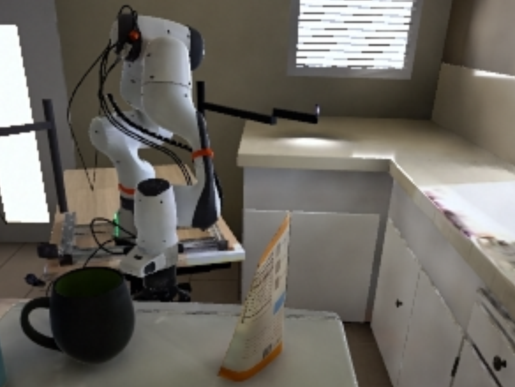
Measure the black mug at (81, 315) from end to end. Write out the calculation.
Actual size ~ 13.8 cm
Opposite edges: (21, 315), (135, 315)
Apparent size = 135 - 21 = 114 px
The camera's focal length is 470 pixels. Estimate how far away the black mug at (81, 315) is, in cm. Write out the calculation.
Depth = focal length * actual size / apparent size = 470 * 13.8 / 114 = 56.9 cm
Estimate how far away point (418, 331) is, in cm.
178.2
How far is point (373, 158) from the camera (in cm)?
217.6
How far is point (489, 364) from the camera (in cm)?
123.2
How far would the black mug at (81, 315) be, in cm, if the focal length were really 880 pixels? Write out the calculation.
Depth = focal length * actual size / apparent size = 880 * 13.8 / 114 = 106.5 cm
